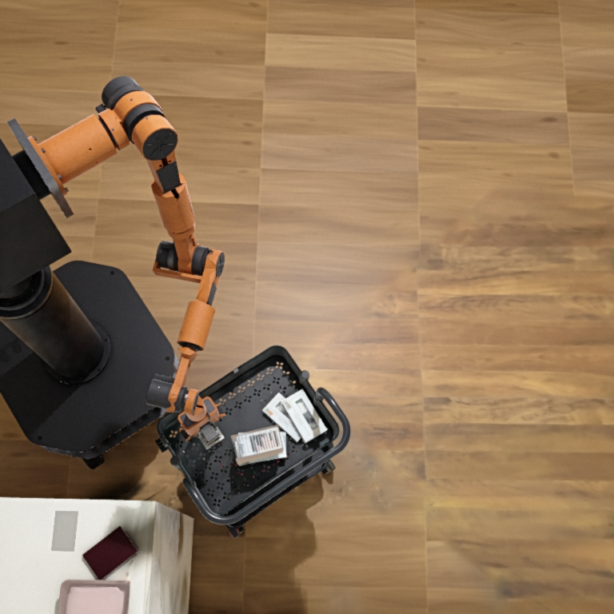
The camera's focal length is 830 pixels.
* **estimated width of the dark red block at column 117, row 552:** 7 centimeters.
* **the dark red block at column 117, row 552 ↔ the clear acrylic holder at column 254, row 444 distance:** 40 centimeters.
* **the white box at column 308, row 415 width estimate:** 6 centimeters.
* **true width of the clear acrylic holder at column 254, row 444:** 11 centimeters.
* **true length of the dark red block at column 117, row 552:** 11 centimeters.
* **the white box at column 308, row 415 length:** 12 centimeters.
